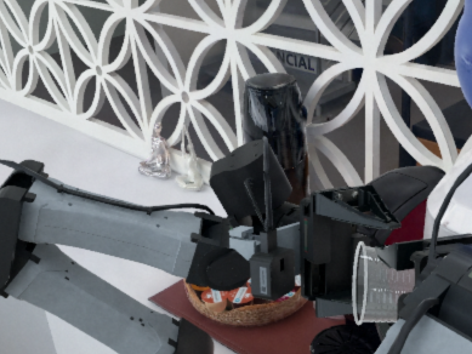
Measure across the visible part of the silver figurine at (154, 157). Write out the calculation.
Actual size ≈ 11.8 cm
Endpoints: (154, 125), (154, 176)
Apparent size = 176 − 125 = 51 px
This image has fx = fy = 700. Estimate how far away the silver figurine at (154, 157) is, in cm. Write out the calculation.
Distance = focal length × actual size / apparent size = 700 × 11.8 / 51 = 162.0 cm
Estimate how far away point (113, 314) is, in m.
0.790
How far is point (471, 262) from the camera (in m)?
0.373
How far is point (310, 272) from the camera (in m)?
0.688
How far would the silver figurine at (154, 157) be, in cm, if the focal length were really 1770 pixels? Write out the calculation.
Distance = focal length × actual size / apparent size = 1770 × 11.8 / 51 = 409.5 cm
